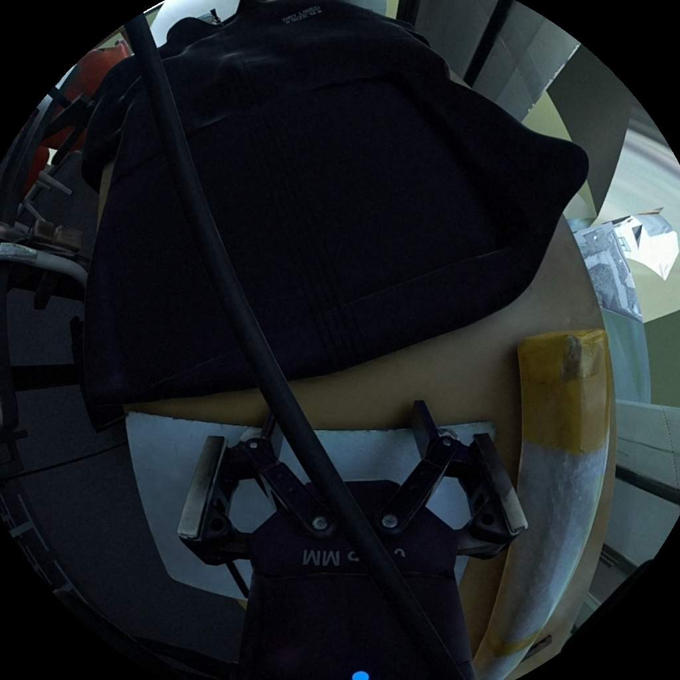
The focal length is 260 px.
1. What distance separates the yellow-and-white block located at (560, 435) from the camera in cm? Answer in JSON.
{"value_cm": 11.7}
2. I want to know how far pixel (303, 518) is from the camera. Report lengths in cm. Answer in JSON.
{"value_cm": 8.1}
3. Does the gap between the lens and pixel (218, 380) exceed 12 cm? Answer in JSON.
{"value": true}
4. How much farther away does pixel (364, 457) sit than pixel (430, 475) in cm? Answer in JSON.
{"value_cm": 6.6}
